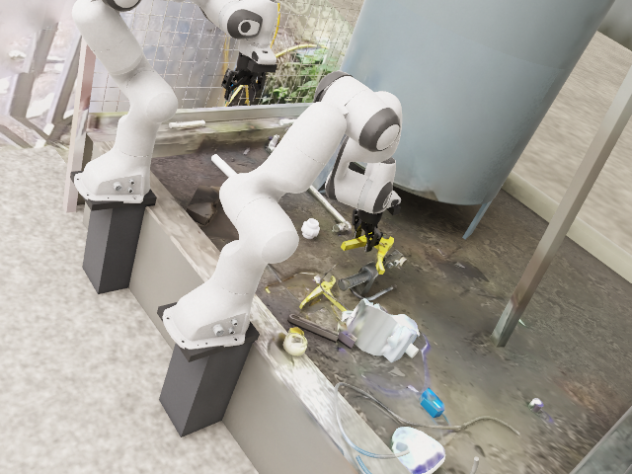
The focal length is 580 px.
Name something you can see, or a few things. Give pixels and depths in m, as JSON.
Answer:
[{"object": "grey pipe welding heater", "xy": [363, 283], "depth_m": 1.912}, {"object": "white plastic bag", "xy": [374, 320], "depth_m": 1.682}, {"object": "thin pipe", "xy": [337, 228], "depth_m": 2.178}, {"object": "yellow pipe cutter", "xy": [382, 250], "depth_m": 1.880}, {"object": "long dark bar", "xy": [341, 329], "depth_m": 1.734}]

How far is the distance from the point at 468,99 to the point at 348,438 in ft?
4.01

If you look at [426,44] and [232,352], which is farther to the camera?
[426,44]

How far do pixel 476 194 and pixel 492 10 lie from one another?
703mm

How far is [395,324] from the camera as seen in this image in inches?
66.16

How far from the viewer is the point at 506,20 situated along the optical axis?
1846mm

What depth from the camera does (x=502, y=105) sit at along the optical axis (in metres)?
2.02

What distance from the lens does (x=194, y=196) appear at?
204.0 centimetres

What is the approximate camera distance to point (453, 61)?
1.94 meters

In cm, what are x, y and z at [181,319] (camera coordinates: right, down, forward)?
(-32.4, 19.8, 140.2)

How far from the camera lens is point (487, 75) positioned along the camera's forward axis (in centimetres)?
194.8

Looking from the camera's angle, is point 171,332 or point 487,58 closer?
point 171,332

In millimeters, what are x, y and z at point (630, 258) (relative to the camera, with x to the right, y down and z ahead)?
(1499, 101, 2776)

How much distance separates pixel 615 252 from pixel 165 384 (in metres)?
2.19

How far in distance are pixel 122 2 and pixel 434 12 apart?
102.3cm

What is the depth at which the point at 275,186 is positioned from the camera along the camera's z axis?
127.3 centimetres

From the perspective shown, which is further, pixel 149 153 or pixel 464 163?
pixel 464 163

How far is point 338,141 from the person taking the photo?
48.62 inches
